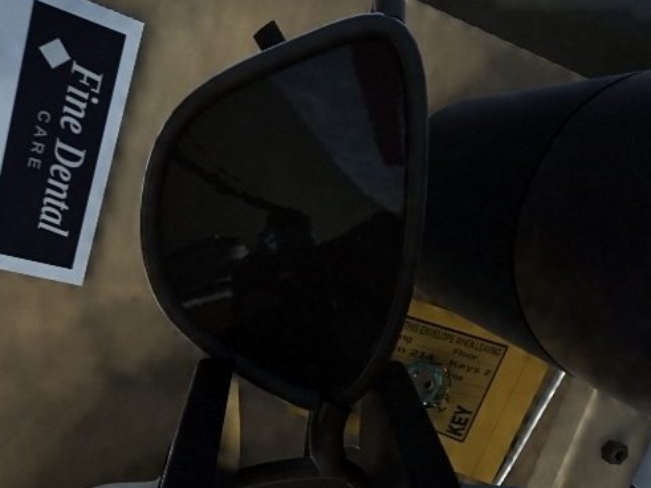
- Tell which is farther away: pixel (170, 52) or the white charging cable at (538, 410).
= white charging cable at (538, 410)
- Estimate how far from the lens the keys at (430, 371) is. (in inches)
= 9
- Need depth of pixel (317, 356) from the camera. (in inches)
= 3
- What depth does the camera see the sunglasses at (308, 147) at in inches?
= 3
- I'd like the distance from the camera to pixel (165, 33). (in inches)
= 6
- Could you estimate how far pixel (3, 476) is from the camera in inches?
= 6
- Could you work out the distance between the white charging cable at (538, 410) and the sunglasses at (308, 147) in inches?
= 10
- Along the viewing direction, how far away is pixel (117, 161) in inches?
= 6
